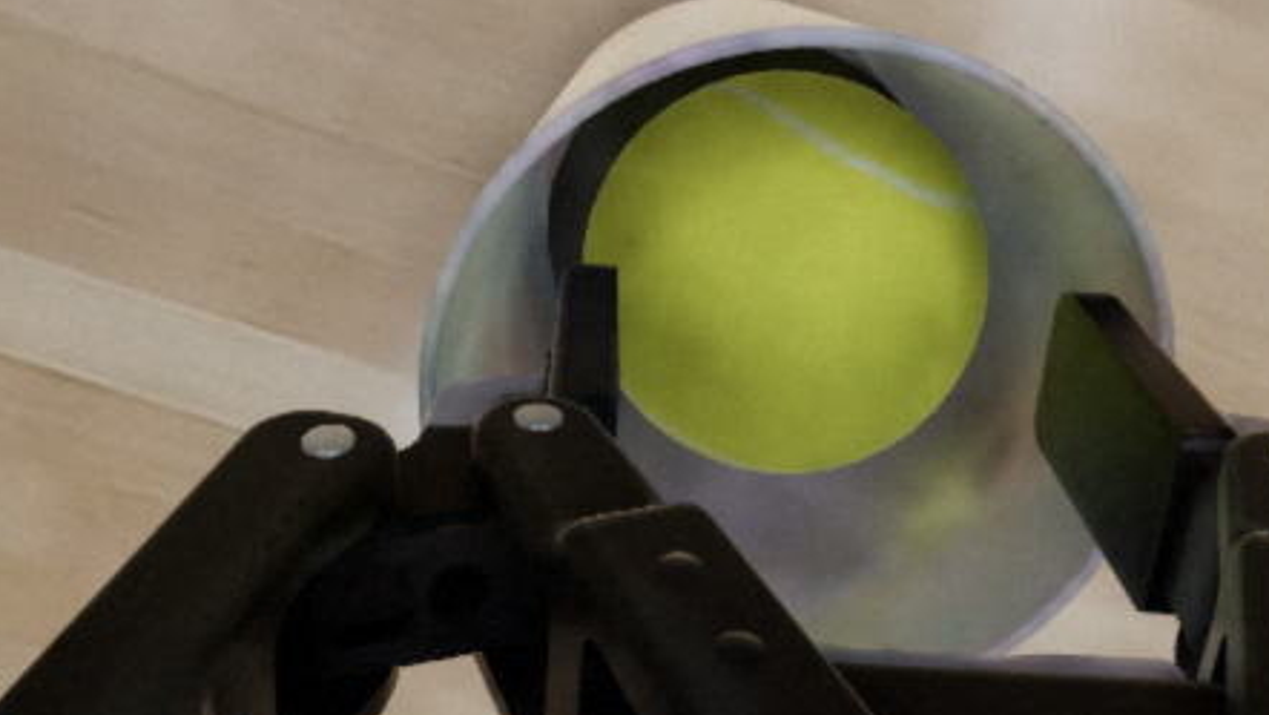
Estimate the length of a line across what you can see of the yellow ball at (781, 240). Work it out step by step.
Real span: about 6.0 cm
Edges: (734, 78), (848, 465)
Span in pixels = sqrt((848 - 734)^2 + (465 - 78)^2) = 403 px
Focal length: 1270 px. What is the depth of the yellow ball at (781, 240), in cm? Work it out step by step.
Depth = focal length * real span / span in pixels = 1270 * 6.0 / 403 = 18.9 cm
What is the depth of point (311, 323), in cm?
29.4
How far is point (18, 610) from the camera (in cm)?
32.0
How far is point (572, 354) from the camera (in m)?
0.134
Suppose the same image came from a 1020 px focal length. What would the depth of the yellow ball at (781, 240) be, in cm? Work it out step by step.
Depth = focal length * real span / span in pixels = 1020 * 6.0 / 403 = 15.2 cm
